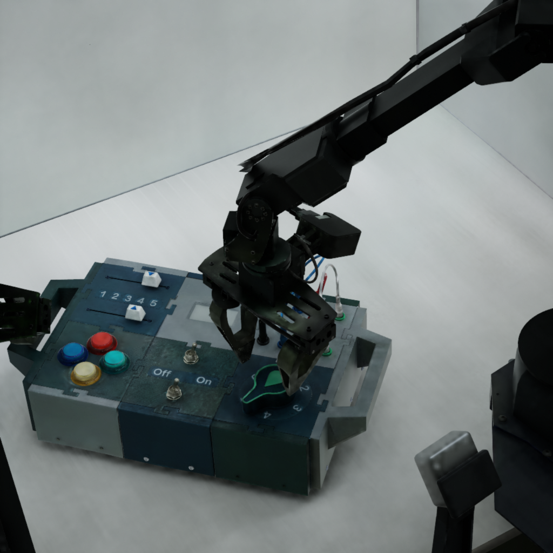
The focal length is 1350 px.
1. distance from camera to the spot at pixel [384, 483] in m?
That's 1.40 m.
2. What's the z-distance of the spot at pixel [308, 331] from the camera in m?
About 1.24 m.
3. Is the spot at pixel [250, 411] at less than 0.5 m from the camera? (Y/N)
N
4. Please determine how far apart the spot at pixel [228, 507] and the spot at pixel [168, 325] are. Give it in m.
Approximately 0.21 m.
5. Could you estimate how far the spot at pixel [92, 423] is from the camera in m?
Somewhere near 1.40 m.
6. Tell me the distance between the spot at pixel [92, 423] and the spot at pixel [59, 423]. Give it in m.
The distance is about 0.04 m.
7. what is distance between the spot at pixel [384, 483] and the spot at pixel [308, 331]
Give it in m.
It comes to 0.24 m.
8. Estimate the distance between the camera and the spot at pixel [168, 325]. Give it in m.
1.46 m or so.
